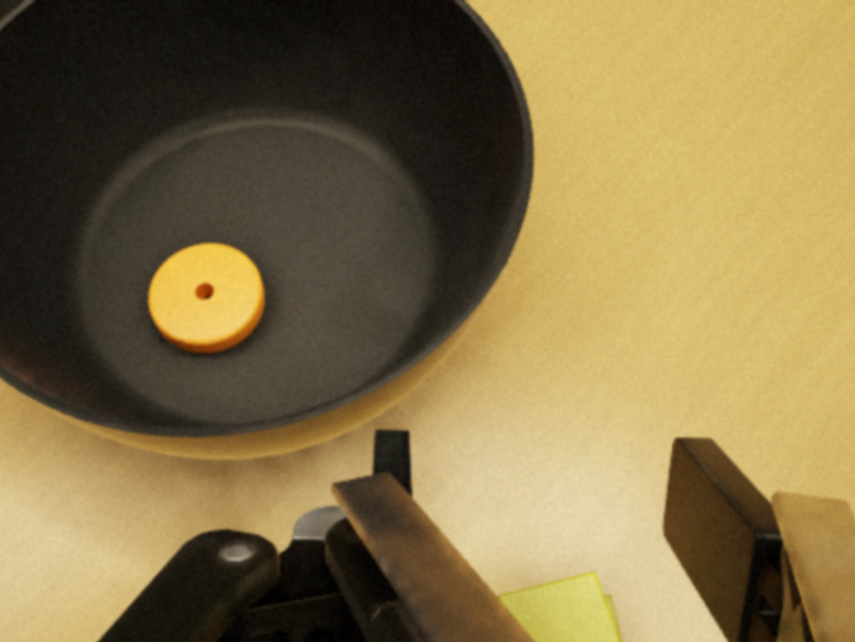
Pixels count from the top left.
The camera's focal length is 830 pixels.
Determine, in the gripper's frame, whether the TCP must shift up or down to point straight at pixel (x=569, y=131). up
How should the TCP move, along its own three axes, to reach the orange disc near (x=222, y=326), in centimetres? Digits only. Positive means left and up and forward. +8.3, +0.1, +9.9
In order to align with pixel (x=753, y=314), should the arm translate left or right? right
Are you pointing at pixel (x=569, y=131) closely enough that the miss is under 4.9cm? No.
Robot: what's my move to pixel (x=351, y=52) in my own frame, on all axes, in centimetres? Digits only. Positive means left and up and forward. +4.4, +8.5, +15.1
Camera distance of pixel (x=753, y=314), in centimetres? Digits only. 27.4
